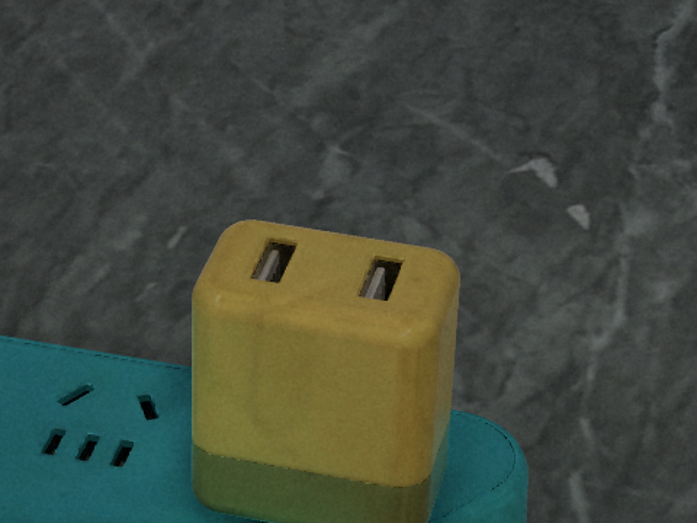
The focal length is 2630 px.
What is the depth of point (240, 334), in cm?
42.5
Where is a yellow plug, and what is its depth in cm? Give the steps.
Location: (270, 435)
Edges: (191, 366), (452, 384)
Span in pixels = √((452 − 191)² + (384 − 366)²) = 262 px
Real span ≈ 4.3 cm
Depth = focal length × real span ÷ span in pixels = 2630 × 4.3 ÷ 262 = 43.2 cm
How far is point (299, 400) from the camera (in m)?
0.429
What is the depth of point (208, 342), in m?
0.428
